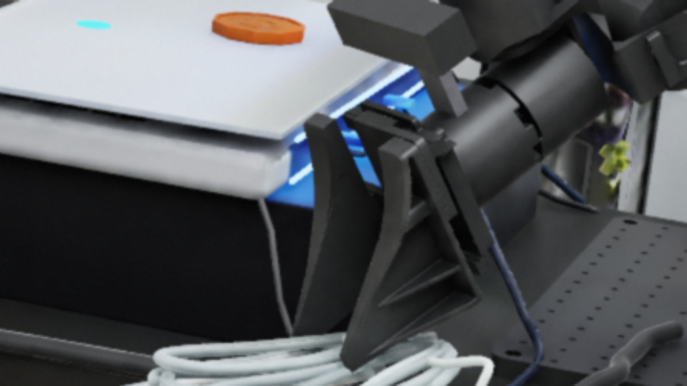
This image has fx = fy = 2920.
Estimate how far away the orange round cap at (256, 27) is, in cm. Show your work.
True size ~ 6.1 cm
Endpoints: (212, 25), (304, 31)
Size in pixels = sqrt((304 - 212)**2 + (31 - 25)**2) = 92 px
Depth = focal length * true size / size in pixels = 2920 * 6.1 / 92 = 193.6 cm
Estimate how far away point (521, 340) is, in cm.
179.1
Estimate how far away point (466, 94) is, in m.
1.554
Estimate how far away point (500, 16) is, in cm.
152.9
